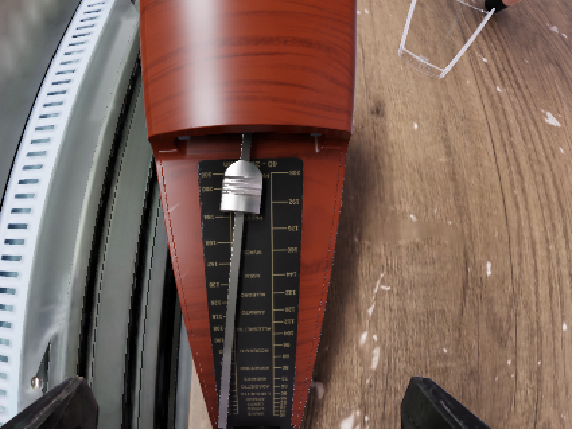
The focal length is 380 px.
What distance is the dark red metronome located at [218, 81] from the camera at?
5 inches

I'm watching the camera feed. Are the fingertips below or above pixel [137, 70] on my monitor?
below

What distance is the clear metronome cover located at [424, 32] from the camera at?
10 inches

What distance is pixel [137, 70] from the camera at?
10 inches

